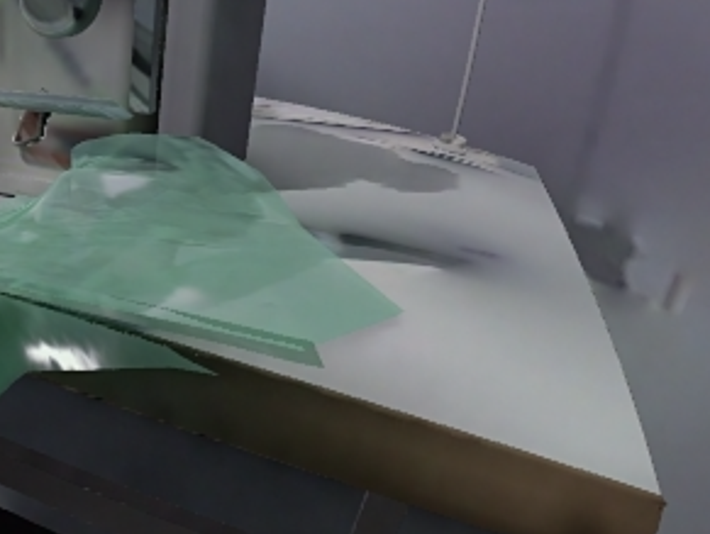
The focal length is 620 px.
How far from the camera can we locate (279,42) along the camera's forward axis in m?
0.965

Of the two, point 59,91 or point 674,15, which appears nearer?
point 59,91

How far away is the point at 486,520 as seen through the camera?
208 mm

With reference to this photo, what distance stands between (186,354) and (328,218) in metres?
0.167

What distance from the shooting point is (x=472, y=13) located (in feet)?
2.914

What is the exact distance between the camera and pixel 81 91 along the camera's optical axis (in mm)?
313

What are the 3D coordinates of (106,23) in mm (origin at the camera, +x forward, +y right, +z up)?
(298, -124, 136)

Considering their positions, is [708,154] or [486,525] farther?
[708,154]

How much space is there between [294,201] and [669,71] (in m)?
0.750

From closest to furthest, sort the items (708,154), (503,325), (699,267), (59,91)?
1. (503,325)
2. (59,91)
3. (708,154)
4. (699,267)

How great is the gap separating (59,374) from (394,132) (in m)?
0.504

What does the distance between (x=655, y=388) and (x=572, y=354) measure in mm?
878

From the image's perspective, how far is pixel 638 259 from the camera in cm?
95.6

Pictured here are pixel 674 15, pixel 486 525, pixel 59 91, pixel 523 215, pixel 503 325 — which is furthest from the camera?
pixel 674 15

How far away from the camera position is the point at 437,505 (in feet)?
0.690

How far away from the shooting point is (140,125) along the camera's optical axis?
0.331 meters

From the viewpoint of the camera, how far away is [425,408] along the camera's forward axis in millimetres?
209

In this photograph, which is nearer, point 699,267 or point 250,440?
point 250,440

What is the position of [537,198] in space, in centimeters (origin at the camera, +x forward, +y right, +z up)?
(54.5, 16.5, 6.4)

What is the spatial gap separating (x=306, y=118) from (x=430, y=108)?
0.369m

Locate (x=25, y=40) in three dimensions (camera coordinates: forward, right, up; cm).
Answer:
(31.0, -18.0, 14.0)

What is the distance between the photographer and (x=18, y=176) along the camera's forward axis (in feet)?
1.100

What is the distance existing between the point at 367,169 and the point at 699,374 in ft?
2.695
